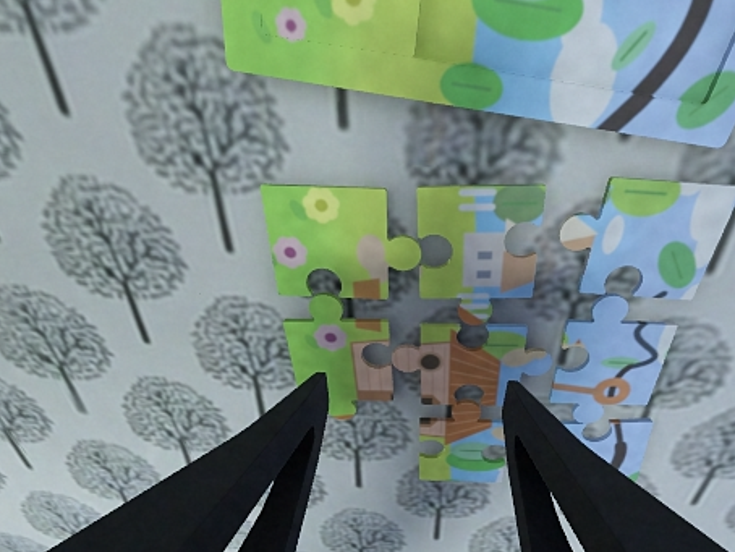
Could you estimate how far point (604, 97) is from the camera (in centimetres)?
9.3

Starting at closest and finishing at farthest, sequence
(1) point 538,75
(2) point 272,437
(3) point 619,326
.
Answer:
(2) point 272,437 < (1) point 538,75 < (3) point 619,326

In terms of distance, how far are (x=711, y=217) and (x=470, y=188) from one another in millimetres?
81

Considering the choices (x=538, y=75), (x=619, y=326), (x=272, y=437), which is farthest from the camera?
(x=619, y=326)

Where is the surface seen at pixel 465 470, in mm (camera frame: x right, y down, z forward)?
(51, 97, 173)

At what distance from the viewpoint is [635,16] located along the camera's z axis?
0.280ft

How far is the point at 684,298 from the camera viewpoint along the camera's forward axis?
0.115m

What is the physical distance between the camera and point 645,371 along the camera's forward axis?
13.2 cm

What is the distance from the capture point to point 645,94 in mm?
92

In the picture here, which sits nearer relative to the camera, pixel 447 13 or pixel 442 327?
pixel 447 13

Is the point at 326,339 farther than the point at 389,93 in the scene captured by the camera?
Yes

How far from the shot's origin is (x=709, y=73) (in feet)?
0.284

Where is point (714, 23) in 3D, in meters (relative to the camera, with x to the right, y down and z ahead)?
(0.093, -0.067, 0.082)

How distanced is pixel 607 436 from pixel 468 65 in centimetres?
16.5

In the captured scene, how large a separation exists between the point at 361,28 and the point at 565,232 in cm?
8.7

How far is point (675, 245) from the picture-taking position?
0.108 metres

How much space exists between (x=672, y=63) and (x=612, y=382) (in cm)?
11.7

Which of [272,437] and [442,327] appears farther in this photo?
[442,327]

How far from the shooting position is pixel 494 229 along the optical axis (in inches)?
4.62

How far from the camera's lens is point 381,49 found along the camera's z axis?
0.325ft

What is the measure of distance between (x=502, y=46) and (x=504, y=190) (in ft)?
0.132

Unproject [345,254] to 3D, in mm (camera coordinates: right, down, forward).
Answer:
(-6, -7, 132)

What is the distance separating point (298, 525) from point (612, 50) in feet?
0.490
